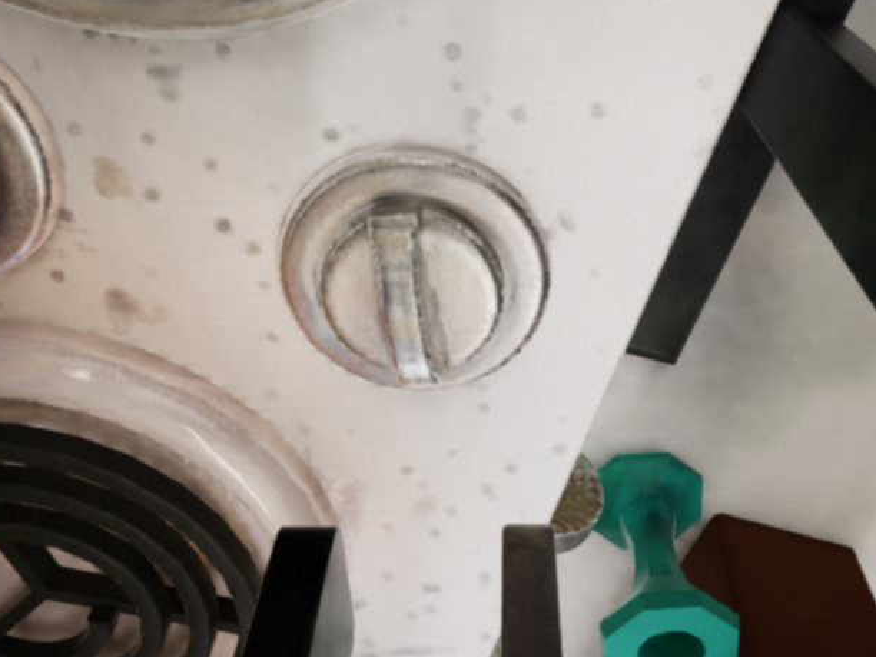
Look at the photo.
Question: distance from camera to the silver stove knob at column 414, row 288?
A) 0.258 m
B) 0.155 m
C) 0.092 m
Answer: B

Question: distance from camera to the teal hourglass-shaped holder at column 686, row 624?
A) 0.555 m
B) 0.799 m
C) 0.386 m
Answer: B

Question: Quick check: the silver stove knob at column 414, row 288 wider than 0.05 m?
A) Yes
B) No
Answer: B

